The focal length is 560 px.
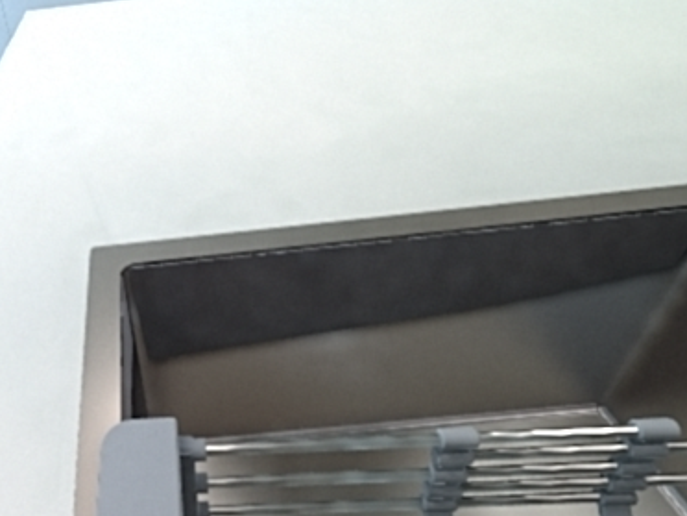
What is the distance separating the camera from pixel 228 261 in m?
0.364

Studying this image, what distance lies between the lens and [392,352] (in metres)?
0.470

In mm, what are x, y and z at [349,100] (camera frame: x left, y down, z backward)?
(8, -153, -568)

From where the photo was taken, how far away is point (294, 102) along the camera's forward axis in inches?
22.02

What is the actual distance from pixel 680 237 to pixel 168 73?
0.468 metres

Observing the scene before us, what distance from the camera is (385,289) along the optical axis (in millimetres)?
424

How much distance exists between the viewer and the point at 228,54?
662 mm

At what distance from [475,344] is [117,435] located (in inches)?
12.32

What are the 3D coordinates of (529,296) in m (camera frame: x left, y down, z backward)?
(-0.112, 0.026, -0.472)

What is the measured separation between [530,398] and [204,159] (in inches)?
13.28

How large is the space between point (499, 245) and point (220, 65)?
0.377 m

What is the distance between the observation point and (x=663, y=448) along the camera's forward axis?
0.325 meters

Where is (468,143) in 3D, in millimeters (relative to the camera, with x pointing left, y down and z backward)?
(-81, -94, -512)

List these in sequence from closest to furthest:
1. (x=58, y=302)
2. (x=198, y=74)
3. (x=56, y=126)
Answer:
(x=58, y=302)
(x=56, y=126)
(x=198, y=74)

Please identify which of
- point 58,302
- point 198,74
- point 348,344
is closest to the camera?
point 58,302

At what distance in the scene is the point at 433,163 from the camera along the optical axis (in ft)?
1.579

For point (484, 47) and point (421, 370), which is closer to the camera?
point (421, 370)

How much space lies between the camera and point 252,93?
0.573 meters

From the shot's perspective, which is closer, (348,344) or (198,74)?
(348,344)

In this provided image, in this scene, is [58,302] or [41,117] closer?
[58,302]

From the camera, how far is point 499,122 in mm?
545

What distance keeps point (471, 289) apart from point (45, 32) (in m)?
0.683

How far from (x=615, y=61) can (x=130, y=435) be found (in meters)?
0.601
